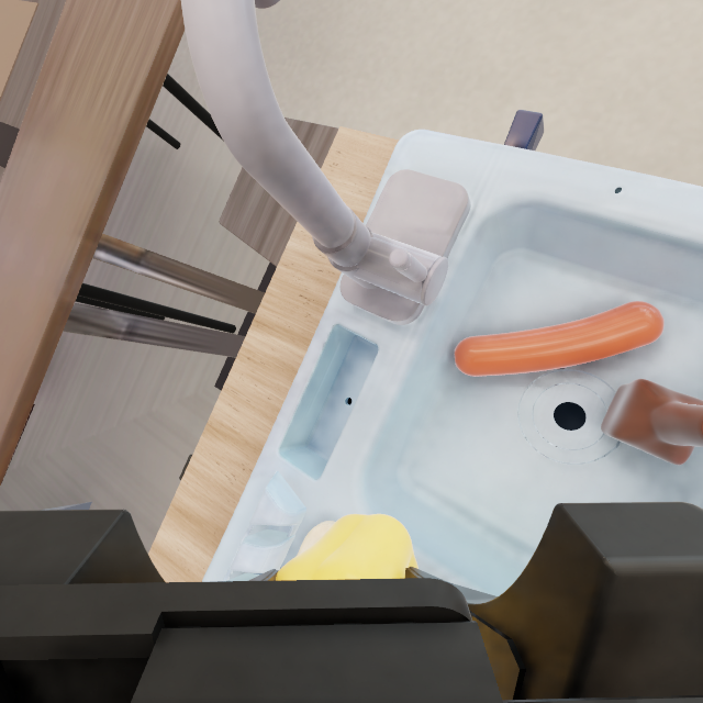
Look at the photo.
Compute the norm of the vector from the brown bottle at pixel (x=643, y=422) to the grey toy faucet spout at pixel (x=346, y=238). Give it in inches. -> 6.5 inches.
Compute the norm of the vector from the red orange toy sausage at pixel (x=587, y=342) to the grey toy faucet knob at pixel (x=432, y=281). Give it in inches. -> 4.3 inches.
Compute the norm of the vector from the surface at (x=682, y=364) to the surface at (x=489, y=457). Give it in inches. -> 4.9 inches.
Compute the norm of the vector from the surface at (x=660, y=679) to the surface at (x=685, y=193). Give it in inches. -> 8.9 inches.
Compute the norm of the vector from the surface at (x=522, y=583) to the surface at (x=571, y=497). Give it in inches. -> 8.8 inches.
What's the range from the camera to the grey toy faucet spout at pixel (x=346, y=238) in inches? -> 7.1 inches.
